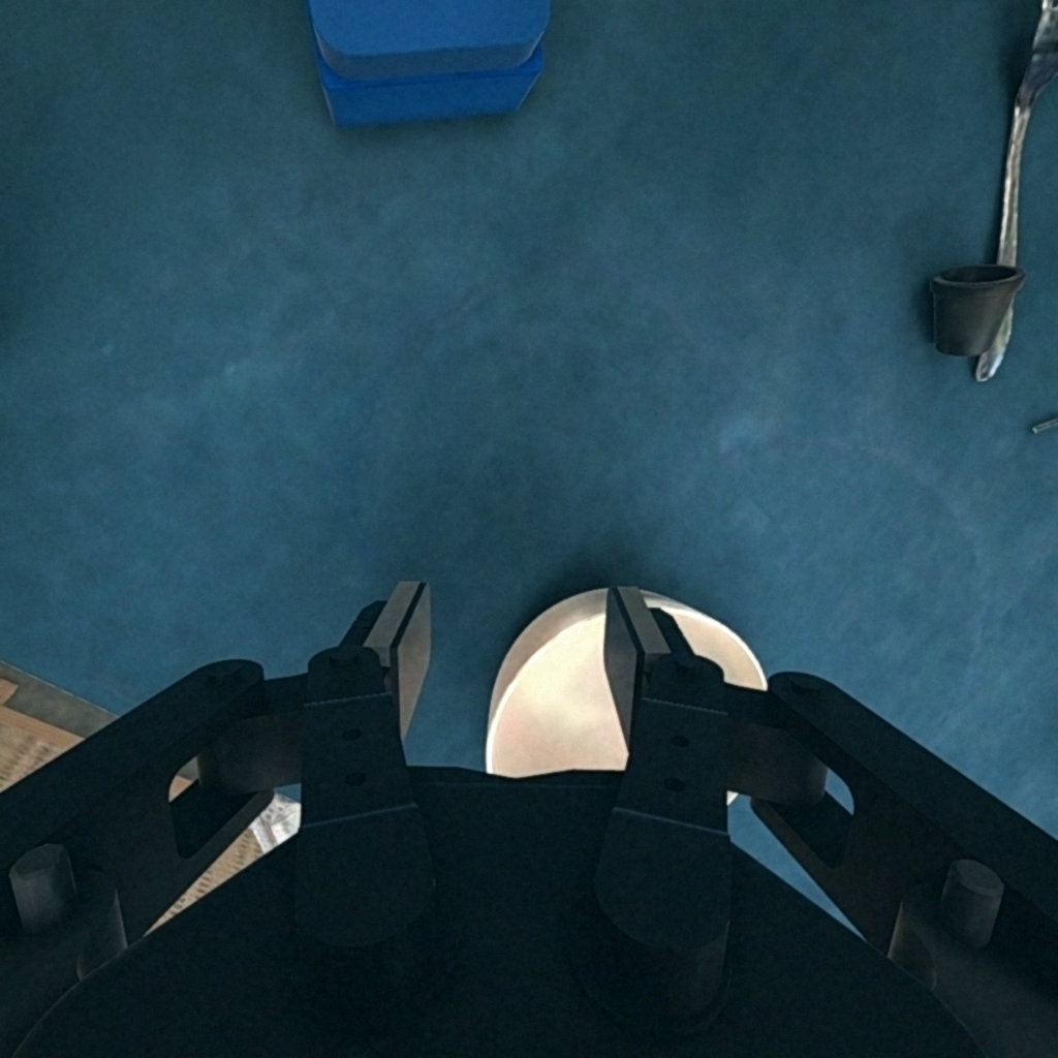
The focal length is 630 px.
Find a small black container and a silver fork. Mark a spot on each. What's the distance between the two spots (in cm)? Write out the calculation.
Small black container: at (973, 323), depth ≈ 25.6 cm
Silver fork: at (1040, 76), depth ≈ 24.4 cm
Difference across the image ≈ 9.3 cm
Depth difference = 25.6 - 24.4 = 1.2 cm
Straight-line distance = √(difference across the image² + depth difference²) = √(9.3² + 1.2²) = 9.4 cm
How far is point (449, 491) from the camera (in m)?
0.258
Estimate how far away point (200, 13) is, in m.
0.195
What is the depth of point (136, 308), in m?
0.215
